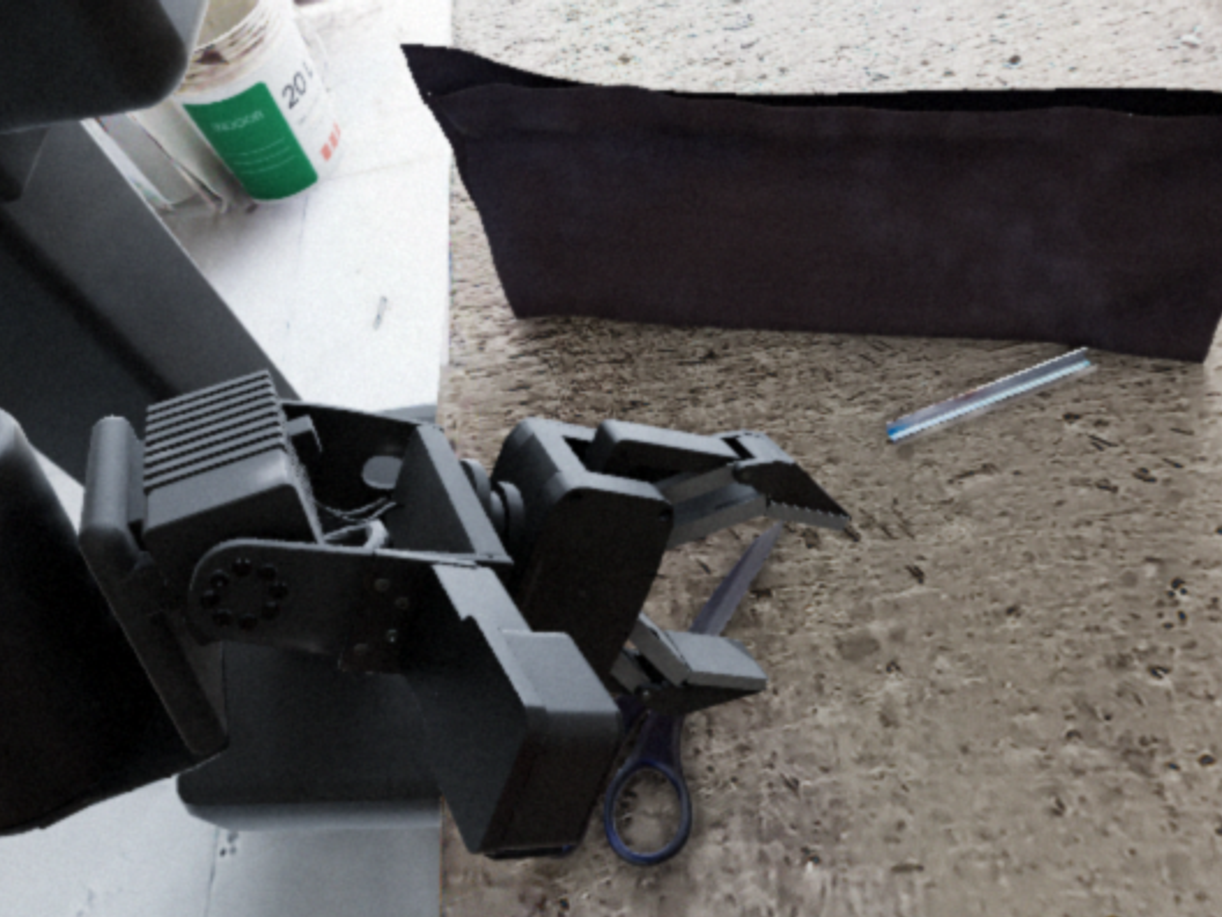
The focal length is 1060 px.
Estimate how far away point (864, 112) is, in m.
0.51
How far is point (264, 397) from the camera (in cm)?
34.5
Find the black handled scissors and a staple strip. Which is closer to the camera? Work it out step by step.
Black handled scissors: at (667, 737), depth: about 54.7 cm
Staple strip: at (1017, 390), depth: about 61.2 cm
Comparison: 54.7 < 61.2
Answer: black handled scissors
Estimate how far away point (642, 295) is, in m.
0.68
